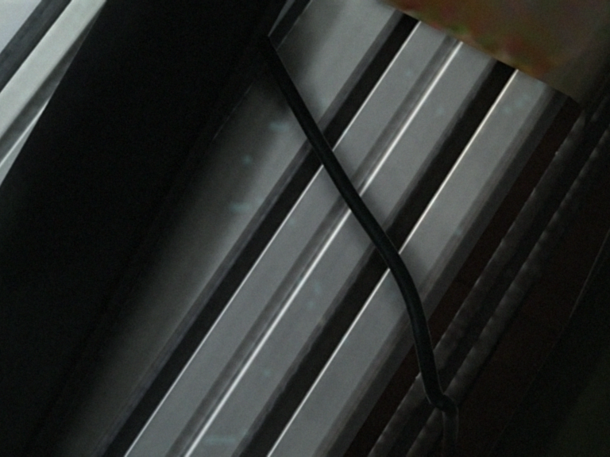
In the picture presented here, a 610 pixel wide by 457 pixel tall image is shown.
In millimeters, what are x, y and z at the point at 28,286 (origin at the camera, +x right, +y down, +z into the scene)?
(-92, 19, 409)

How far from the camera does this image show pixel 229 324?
0.42 metres

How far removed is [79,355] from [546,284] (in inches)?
33.49

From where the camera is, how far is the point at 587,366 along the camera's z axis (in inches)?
18.40

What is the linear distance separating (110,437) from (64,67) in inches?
5.60

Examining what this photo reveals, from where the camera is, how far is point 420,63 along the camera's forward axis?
0.45 metres

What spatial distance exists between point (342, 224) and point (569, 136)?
0.65 m

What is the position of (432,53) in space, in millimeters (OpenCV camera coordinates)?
(47, -64, 452)

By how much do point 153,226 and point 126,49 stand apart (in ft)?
0.22

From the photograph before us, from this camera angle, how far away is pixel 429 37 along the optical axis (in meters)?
0.46

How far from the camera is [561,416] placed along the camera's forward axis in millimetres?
462

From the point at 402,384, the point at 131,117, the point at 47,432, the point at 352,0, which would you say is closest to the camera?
the point at 47,432

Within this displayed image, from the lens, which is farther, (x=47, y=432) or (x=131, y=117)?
(x=131, y=117)

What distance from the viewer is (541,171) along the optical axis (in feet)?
4.06

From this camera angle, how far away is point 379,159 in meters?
0.44

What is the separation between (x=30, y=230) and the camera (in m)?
0.42

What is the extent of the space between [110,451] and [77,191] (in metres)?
0.09

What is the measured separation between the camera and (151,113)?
429 mm

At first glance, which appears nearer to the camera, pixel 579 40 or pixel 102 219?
pixel 102 219

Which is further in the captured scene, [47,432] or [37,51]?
[37,51]

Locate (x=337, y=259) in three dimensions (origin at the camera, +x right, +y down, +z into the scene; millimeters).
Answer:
(11, 11, 427)

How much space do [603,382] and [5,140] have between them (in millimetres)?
240

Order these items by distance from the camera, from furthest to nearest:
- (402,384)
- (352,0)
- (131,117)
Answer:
1. (402,384)
2. (352,0)
3. (131,117)
